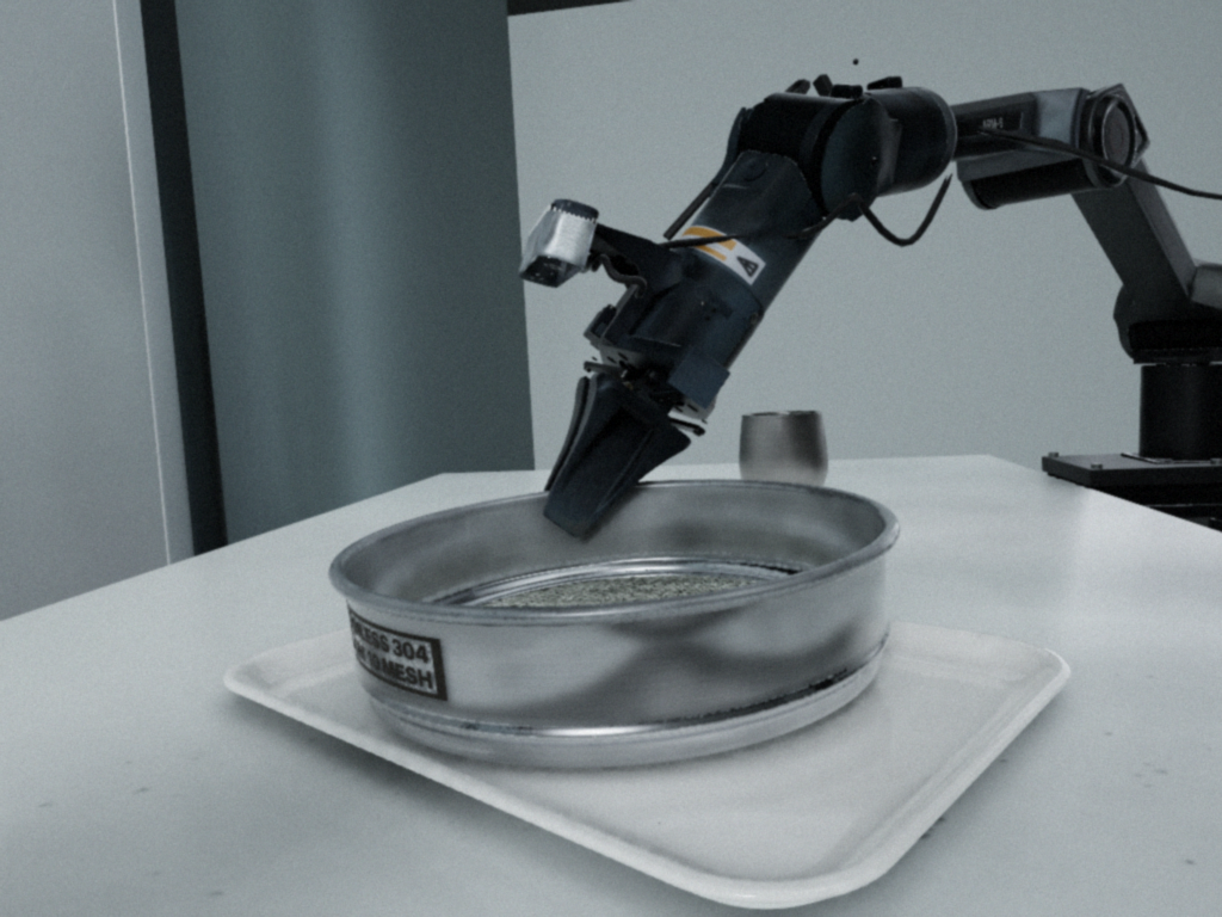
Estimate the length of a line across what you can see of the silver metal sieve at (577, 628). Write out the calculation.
Physical size ≈ 17.1 cm
Edges: (354, 652), (886, 597)
Size in the image = √((886 − 354)² + (652 − 597)²) = 535 px
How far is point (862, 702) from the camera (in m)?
0.287
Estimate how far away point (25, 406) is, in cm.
104.0
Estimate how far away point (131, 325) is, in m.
1.235
